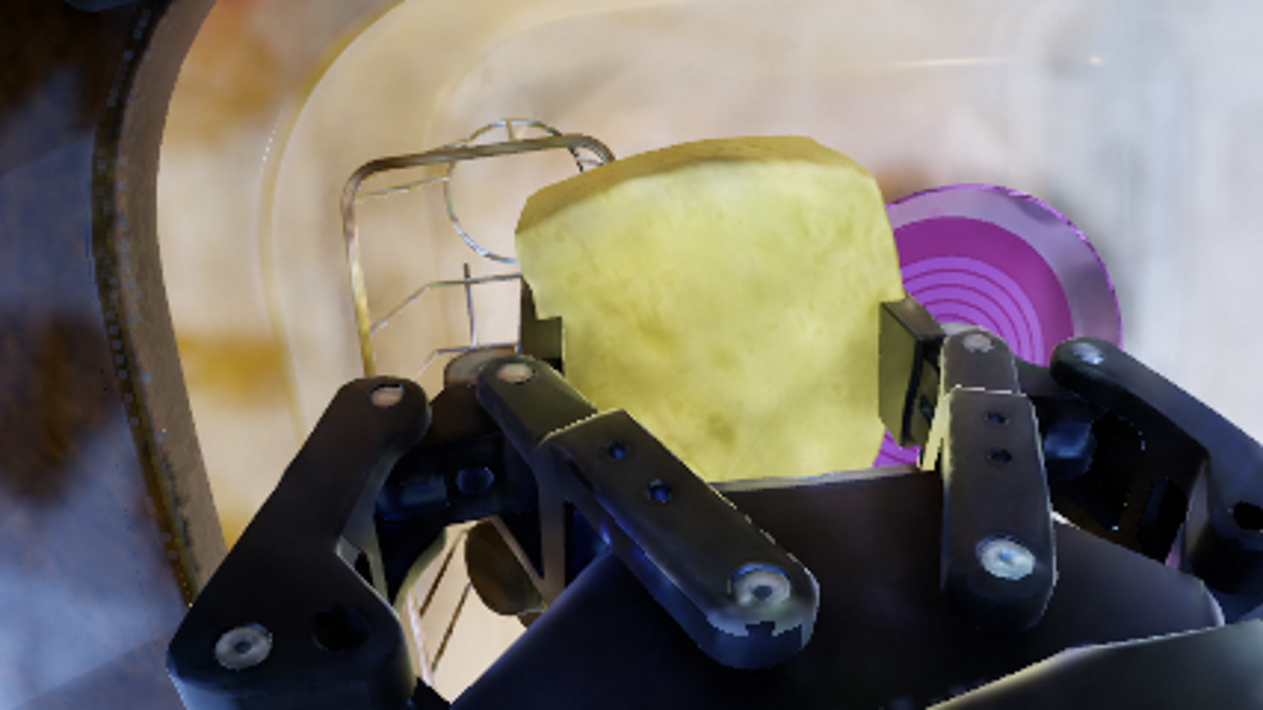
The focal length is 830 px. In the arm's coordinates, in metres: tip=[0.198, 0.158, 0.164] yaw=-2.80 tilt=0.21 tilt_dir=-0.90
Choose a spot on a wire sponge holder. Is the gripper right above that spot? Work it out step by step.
Wire sponge holder: pixel (433, 158)
Where the gripper would land: (641, 203)
Error right in the picture ≈ -0.060 m
Error up in the picture ≈ 0.031 m
Picture right, in the arm's axes = (cos(yaw), sin(yaw)) = (cos(-2.80), sin(-2.80)) = (-0.942, -0.335)
Picture up, in the arm's axes = (-sin(yaw), cos(yaw)) = (0.335, -0.942)
Move = error right × picture right + error up × picture up = -0.060 × (-0.942, -0.335) + 0.031 × (0.335, -0.942) = (0.067, -0.009) m
Target = tip + move = (0.198, 0.158) + (0.067, -0.009) = (0.265, 0.149) m
Length of the move = √(0.067² + (-0.009)²) = 0.068 m
Lined up (within 0.02 m)? 0.068 ≥ 0.02, so no
